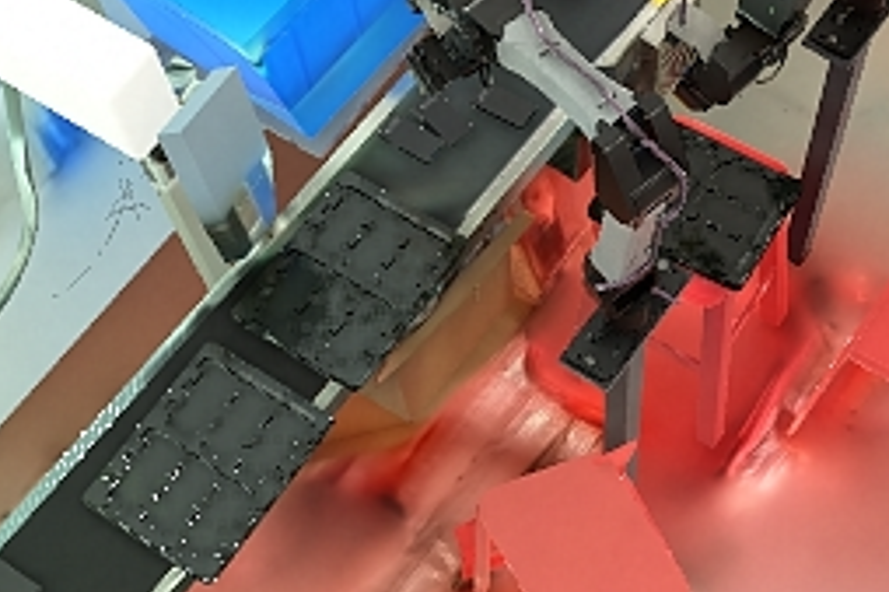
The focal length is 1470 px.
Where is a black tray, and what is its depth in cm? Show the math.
Location: (173, 499)
Edge pixels: (144, 545), (270, 378)
Span in the image = sqrt((270 - 144)**2 + (545 - 378)**2) = 209 px
Actual span ~ 27.6 cm
Depth = focal length * actual span / span in the image = 1470 * 27.6 / 209 = 194.1 cm
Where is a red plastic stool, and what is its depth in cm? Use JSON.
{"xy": [715, 359], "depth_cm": 247.0}
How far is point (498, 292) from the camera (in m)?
2.775
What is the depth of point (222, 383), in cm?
198.8
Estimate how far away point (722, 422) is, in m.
2.706
